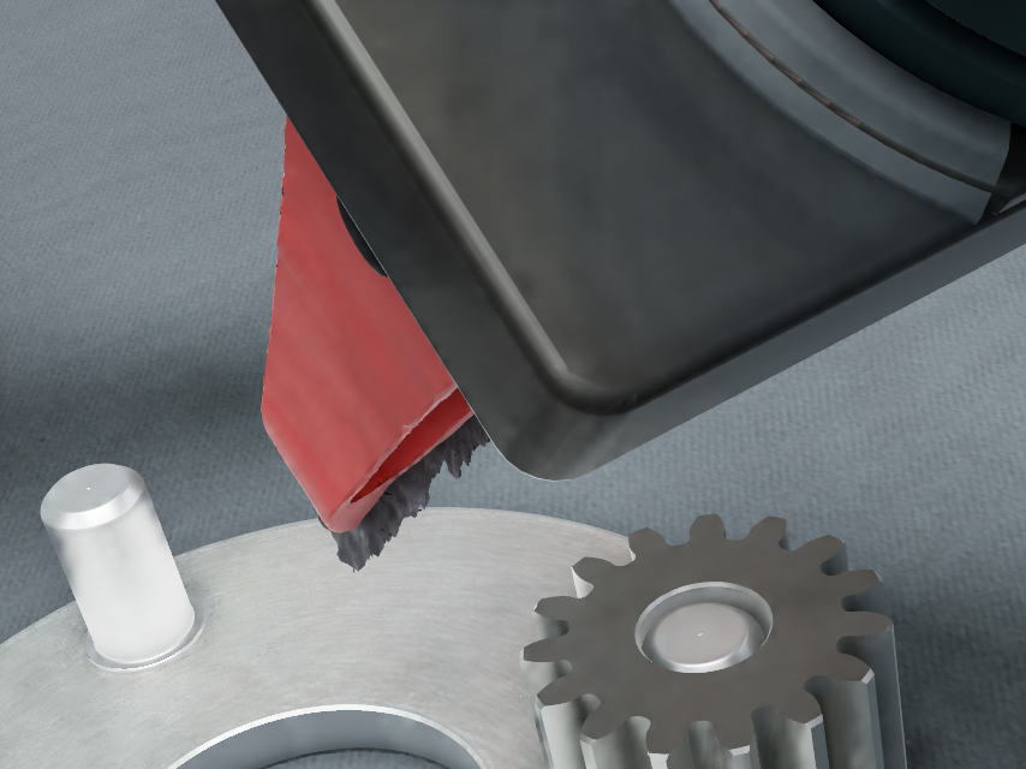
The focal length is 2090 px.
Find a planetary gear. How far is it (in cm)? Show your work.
Location: (811, 695)
Edge pixels: (543, 756), (897, 673)
Size in the image = √((897 − 543)² + (756 − 673)²) = 364 px
Actual size ≈ 4.1 cm
Depth = focal length × actual size ÷ size in the image = 2090 × 4.1 ÷ 364 = 23.5 cm
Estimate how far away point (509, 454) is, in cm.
12.7
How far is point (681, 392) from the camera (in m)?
0.12
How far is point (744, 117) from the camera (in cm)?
12.6
